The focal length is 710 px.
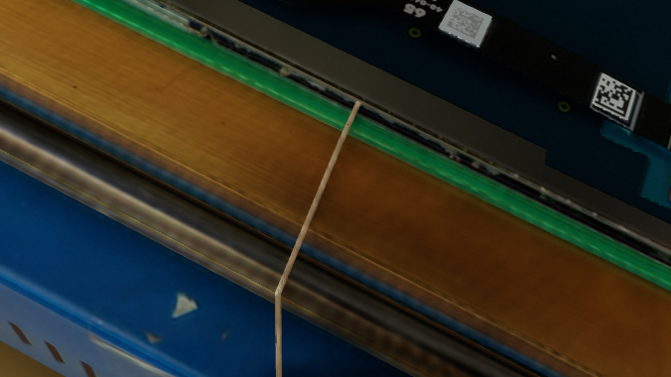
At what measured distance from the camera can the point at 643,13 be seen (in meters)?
0.151

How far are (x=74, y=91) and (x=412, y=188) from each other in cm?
6.2

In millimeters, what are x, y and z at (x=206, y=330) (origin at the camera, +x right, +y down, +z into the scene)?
(-25, 27, 133)

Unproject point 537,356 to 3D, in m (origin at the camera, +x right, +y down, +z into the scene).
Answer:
(0.034, 0.029, 0.120)

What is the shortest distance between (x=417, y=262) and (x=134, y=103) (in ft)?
0.187

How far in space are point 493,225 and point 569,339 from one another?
23 millimetres

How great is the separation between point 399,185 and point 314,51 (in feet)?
0.095

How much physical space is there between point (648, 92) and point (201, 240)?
8.9 centimetres

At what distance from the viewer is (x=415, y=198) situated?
126 mm

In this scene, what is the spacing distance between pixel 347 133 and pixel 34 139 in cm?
5.4

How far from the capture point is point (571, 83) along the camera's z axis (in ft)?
0.441

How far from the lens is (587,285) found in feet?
0.406

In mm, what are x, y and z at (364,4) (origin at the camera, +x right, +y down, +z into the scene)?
(5, -34, 134)

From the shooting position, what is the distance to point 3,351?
0.203 metres

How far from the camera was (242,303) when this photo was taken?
0.137 metres

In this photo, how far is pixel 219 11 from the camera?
13.0cm

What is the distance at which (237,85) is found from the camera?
0.131 meters

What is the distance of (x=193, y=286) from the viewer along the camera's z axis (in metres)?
0.136
